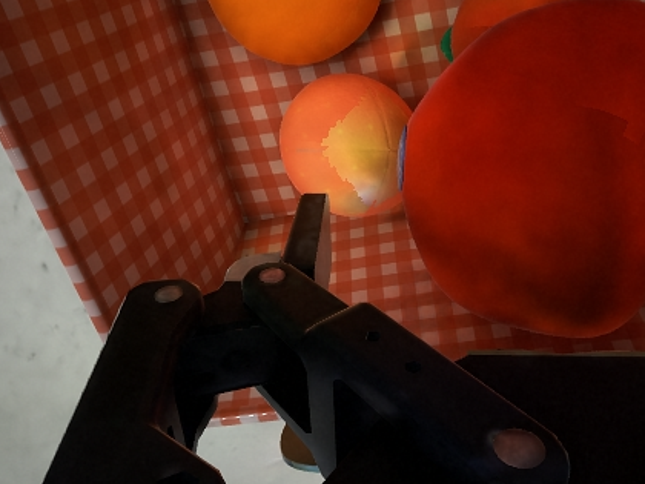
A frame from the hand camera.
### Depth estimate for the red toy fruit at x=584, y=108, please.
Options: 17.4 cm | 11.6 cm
11.6 cm

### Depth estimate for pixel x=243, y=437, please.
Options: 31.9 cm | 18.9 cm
31.9 cm

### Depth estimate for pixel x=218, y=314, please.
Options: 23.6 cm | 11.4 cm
11.4 cm

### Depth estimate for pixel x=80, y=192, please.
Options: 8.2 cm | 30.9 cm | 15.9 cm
15.9 cm

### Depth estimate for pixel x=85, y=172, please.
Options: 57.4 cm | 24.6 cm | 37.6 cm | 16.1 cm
16.1 cm

